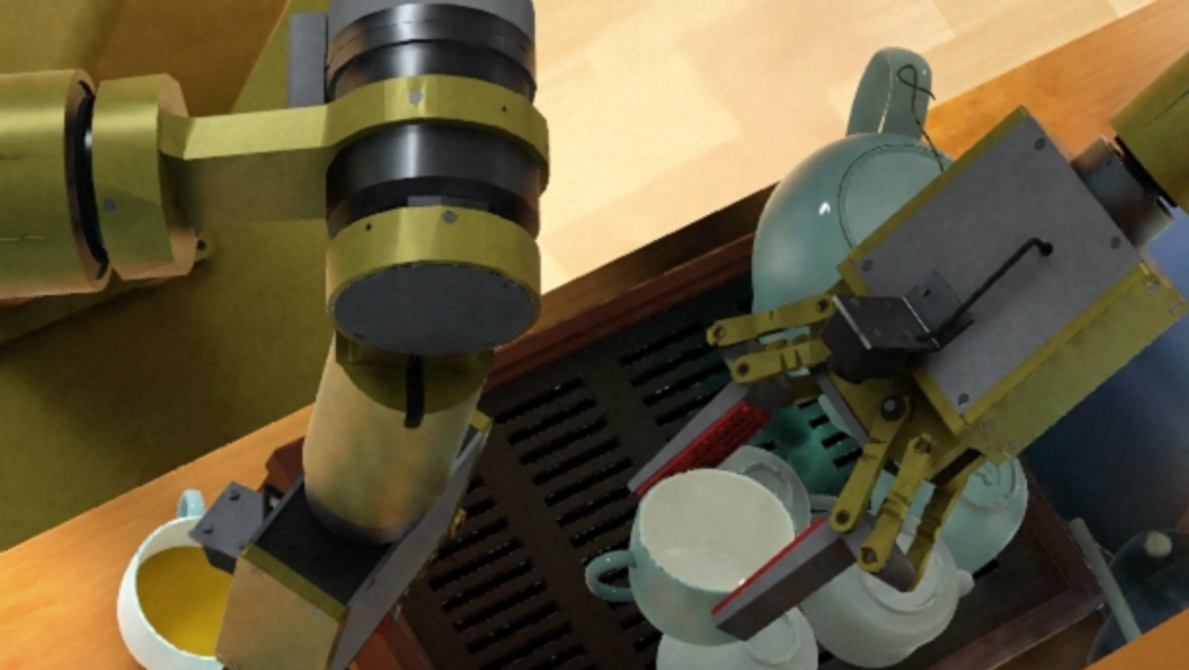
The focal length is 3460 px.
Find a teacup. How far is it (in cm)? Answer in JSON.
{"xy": [703, 514], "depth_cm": 134.8}
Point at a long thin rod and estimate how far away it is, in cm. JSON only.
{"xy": [1109, 588], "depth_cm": 154.4}
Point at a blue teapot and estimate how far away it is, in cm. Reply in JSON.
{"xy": [801, 239], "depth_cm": 145.1}
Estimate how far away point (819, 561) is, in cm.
128.3
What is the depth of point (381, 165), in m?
0.993
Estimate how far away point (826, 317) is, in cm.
130.2
